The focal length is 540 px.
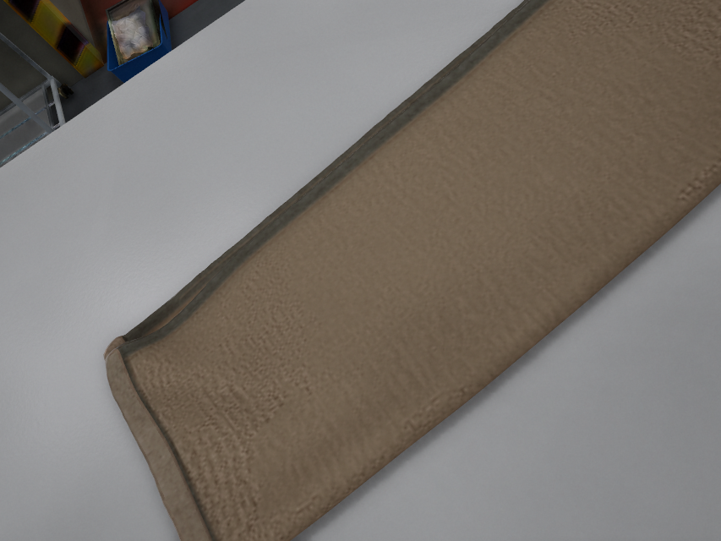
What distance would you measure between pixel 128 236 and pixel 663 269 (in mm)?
332

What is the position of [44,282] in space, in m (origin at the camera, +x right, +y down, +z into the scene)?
(-0.229, 0.009, 0.383)

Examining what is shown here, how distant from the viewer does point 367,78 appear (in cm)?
37.0

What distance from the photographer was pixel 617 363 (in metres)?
0.25

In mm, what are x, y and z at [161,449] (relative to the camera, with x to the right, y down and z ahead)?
(-111, 100, 296)

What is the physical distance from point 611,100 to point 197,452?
299 millimetres

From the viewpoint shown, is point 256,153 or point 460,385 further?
point 256,153

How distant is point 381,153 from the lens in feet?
1.10

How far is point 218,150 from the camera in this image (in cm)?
38.5

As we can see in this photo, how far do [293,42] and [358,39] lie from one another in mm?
54

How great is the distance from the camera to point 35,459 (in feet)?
1.06

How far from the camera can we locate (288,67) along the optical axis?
39.9cm

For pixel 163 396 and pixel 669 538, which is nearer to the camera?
pixel 669 538

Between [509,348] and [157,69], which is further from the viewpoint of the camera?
[157,69]

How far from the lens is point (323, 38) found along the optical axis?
15.75 inches

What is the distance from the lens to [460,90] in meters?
0.34

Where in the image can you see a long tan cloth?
(527, 208)

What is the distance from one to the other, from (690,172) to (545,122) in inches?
3.09
